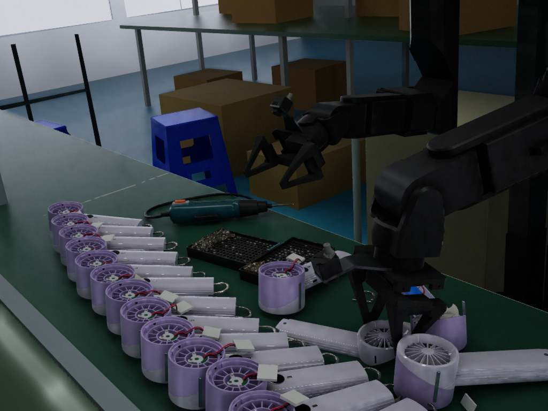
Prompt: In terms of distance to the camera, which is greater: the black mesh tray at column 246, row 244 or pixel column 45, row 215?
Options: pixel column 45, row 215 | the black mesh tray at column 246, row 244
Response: pixel column 45, row 215

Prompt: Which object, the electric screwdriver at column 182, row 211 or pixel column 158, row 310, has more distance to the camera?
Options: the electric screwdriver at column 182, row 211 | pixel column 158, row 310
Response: the electric screwdriver at column 182, row 211

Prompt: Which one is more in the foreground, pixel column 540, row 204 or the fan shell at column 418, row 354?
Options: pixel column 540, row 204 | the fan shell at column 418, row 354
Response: the fan shell at column 418, row 354

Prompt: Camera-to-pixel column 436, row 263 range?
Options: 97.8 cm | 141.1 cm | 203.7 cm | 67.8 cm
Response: 203.7 cm

